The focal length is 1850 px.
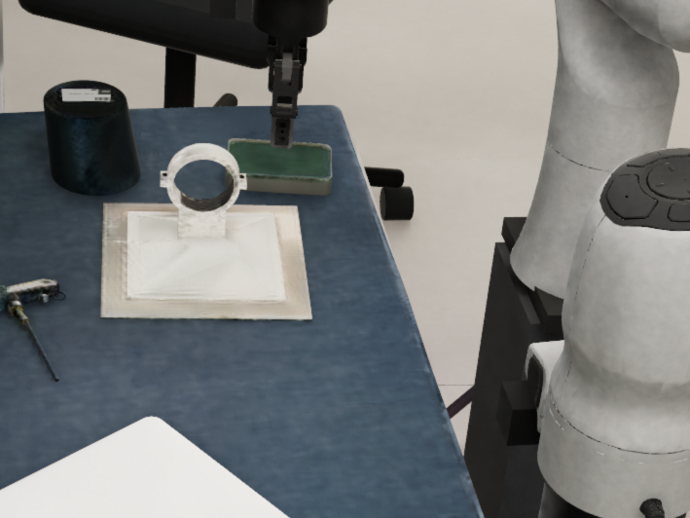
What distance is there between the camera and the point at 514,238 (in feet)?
5.97

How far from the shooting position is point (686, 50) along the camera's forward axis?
1.55 m

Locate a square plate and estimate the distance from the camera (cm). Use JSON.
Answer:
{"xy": [233, 277], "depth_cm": 172.6}

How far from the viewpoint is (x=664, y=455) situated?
0.91m

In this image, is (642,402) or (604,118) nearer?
(642,402)

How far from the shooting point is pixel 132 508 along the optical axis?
4.740 feet

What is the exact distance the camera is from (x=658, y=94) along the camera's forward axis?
1.64m

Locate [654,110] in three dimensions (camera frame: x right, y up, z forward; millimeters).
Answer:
(275, 132, 1646)

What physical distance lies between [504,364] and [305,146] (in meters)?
0.32

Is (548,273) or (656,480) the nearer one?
(656,480)

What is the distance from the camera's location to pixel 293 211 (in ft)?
6.08

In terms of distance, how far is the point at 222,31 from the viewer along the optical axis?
9.024 feet

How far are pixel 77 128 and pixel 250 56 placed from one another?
3.140 feet

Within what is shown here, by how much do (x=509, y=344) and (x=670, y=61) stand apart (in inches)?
12.78

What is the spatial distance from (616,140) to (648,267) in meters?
0.82

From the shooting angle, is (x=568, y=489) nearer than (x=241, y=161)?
Yes

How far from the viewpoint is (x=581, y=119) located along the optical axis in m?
1.66

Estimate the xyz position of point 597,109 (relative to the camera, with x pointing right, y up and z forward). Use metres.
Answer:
(0.224, 0.133, 1.643)

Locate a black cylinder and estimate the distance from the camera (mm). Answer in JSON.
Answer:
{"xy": [90, 137], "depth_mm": 1821}
